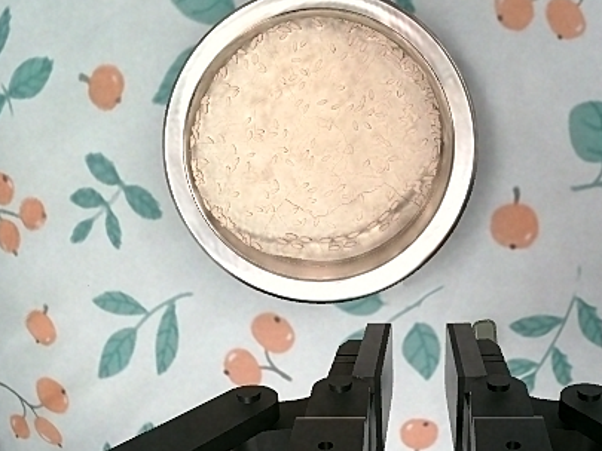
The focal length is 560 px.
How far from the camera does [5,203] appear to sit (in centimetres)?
31.3

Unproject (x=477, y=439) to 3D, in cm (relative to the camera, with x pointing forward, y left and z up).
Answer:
(8.1, -2.7, -3.4)

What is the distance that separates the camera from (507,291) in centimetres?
26.4

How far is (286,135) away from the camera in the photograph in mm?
246

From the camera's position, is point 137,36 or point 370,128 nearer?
point 370,128

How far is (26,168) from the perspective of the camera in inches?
12.03

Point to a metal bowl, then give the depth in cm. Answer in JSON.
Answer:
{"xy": [348, 281], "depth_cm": 24.0}

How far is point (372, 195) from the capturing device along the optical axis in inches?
9.63

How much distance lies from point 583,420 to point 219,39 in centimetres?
20.1

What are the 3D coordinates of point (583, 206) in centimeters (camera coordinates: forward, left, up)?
(24.9, -13.6, 1.0)

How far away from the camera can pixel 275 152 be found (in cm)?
24.8

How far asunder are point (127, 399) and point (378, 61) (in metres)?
0.241

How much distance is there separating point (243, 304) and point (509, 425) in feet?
0.720

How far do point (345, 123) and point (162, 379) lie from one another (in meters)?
0.181

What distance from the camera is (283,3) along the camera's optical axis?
0.729ft

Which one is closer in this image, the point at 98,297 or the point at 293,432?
the point at 293,432

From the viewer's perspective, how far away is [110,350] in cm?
31.7

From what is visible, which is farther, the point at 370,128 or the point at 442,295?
the point at 442,295
